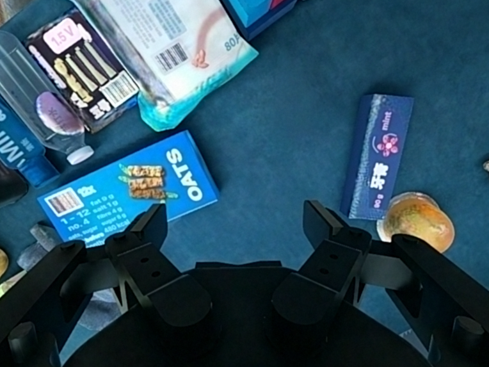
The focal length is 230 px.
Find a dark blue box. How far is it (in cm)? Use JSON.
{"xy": [361, 193], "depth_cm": 30.5}
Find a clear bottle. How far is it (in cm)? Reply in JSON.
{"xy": [26, 89], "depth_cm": 26.5}
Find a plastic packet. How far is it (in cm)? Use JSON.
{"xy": [189, 62], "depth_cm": 24.8}
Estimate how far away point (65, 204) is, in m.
0.304
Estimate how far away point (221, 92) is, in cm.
31.0
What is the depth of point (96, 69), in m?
0.288
